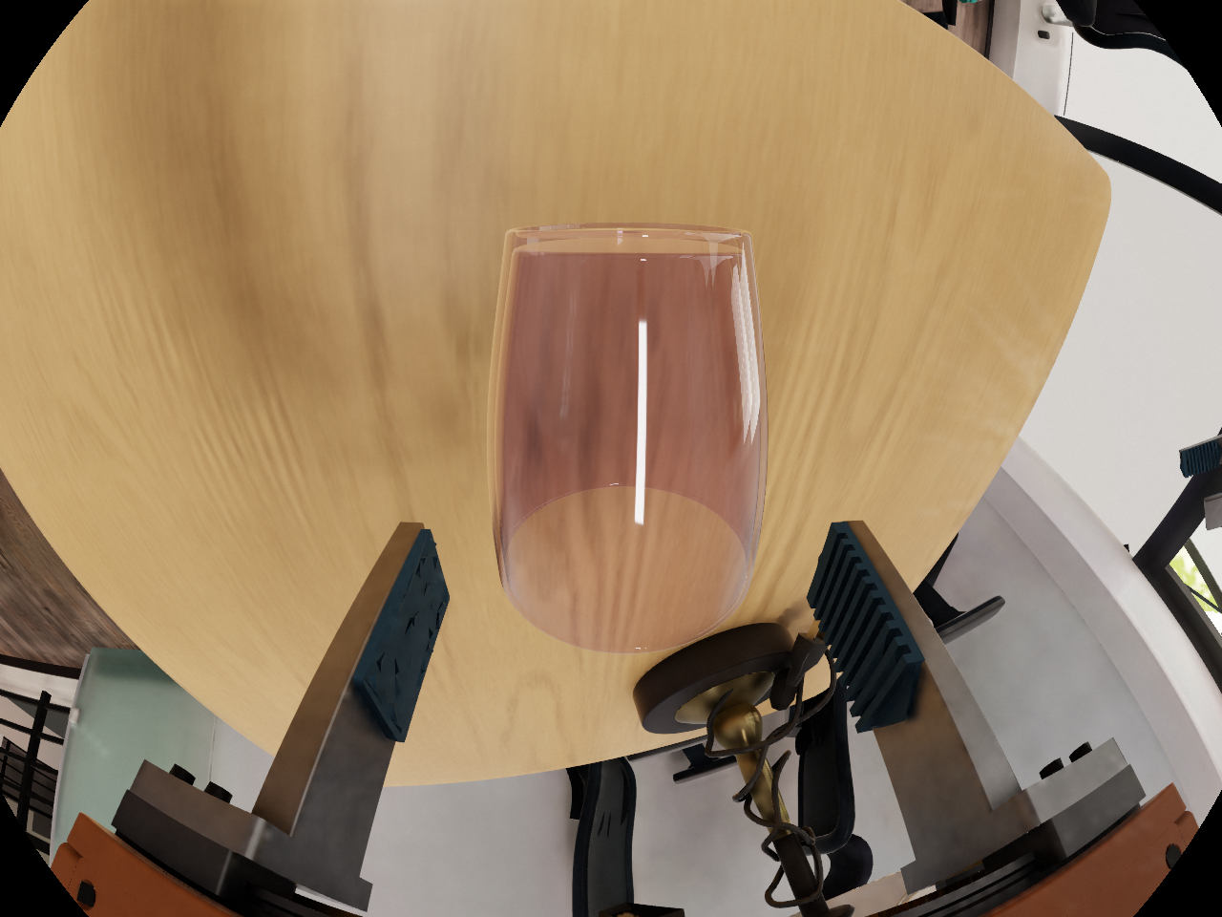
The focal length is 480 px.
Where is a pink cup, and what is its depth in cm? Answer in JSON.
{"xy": [580, 428], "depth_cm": 8.7}
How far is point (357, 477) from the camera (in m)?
0.151
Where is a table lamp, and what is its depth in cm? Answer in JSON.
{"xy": [733, 674], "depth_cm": 28.6}
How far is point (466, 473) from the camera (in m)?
0.163
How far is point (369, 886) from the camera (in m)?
0.051
